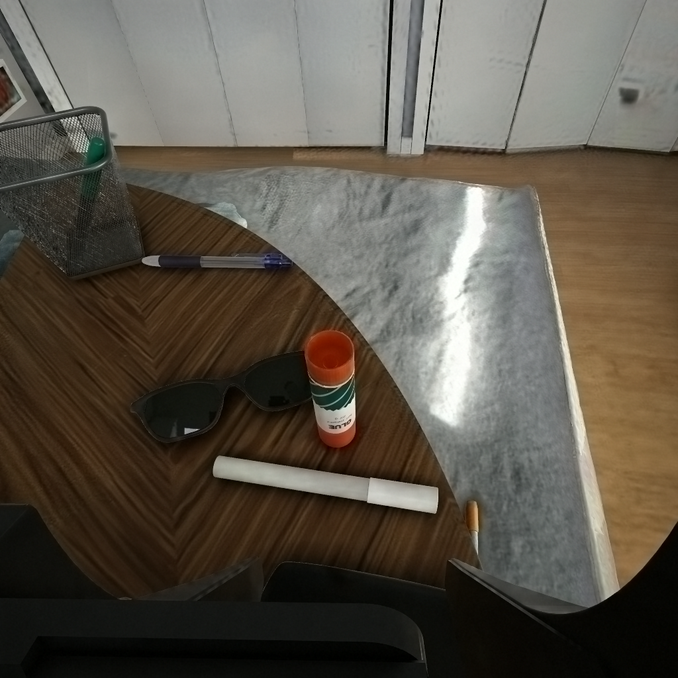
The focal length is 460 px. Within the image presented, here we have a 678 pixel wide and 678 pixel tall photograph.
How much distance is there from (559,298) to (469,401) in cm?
98.0

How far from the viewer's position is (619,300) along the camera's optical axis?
1.634 m

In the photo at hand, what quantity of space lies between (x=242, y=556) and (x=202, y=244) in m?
0.289

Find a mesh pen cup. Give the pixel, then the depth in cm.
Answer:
(102, 265), 41.9 cm

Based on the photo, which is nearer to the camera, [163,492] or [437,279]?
[163,492]

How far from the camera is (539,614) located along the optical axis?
0.080m

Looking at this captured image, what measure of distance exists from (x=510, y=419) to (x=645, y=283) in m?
1.197

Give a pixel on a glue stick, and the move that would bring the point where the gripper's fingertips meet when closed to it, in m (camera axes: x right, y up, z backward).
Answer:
[339,416], offset (-0.005, 0.027, -0.133)

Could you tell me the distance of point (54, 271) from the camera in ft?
1.419

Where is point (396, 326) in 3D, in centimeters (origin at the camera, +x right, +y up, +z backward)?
(12.3, 2.8, -98.2)

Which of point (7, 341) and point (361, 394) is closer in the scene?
point (361, 394)

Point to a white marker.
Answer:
(330, 480)

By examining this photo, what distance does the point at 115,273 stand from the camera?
1.405ft

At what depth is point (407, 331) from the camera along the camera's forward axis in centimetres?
97.2

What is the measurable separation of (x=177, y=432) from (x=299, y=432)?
8.4cm

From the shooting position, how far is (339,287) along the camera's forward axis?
1052 millimetres

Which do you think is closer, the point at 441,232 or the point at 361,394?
the point at 361,394

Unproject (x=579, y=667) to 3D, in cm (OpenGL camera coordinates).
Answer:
(3.4, -4.7, -6.6)

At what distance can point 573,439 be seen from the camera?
2.886 ft

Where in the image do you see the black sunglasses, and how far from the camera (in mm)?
(165, 412), 319 mm

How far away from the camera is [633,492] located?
123.4 centimetres
